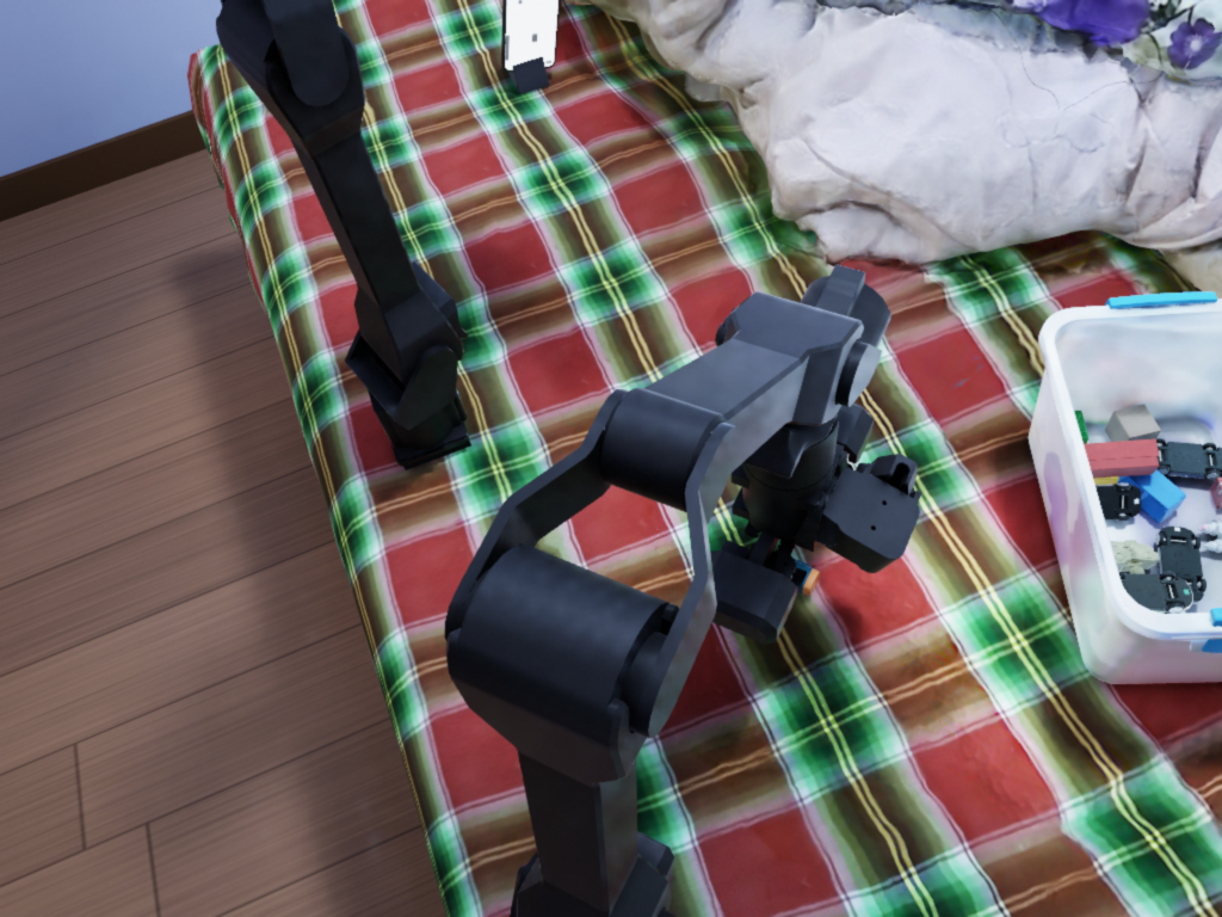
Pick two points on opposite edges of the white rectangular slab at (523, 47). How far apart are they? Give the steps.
True size ≈ 6.2 cm
Endpoints: (501, 47), (555, 47)
Apparent size = 555 - 501 = 54 px
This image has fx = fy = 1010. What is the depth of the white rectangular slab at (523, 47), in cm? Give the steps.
Distance from the camera = focal length * true size / apparent size = 1010 * 6.2 / 54 = 116.0 cm
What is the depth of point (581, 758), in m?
0.37
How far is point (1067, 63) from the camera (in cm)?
82.6
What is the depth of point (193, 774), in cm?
125.2
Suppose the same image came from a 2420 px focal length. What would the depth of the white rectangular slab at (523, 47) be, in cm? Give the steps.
Distance from the camera = focal length * true size / apparent size = 2420 * 6.2 / 54 = 277.9 cm
